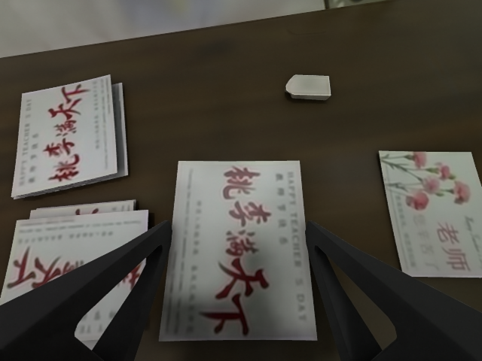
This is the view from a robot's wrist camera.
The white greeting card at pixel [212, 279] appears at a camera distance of 0.10m.
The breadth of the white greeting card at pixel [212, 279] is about 0.09m.
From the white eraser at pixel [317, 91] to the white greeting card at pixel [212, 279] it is 0.19m.
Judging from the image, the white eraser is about 0.05m long.
